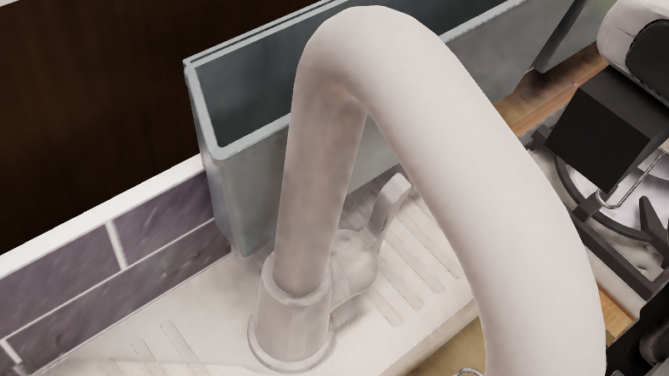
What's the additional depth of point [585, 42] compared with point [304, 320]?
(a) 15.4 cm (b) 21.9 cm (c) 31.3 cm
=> (a)
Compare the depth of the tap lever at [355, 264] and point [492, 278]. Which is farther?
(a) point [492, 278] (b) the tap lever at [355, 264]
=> (b)
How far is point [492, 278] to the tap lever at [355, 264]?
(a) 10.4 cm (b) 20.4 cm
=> (b)
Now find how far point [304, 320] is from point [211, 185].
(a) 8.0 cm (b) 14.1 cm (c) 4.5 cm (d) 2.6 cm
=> (a)
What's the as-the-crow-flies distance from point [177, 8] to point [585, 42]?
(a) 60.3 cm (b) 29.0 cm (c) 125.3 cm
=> (b)
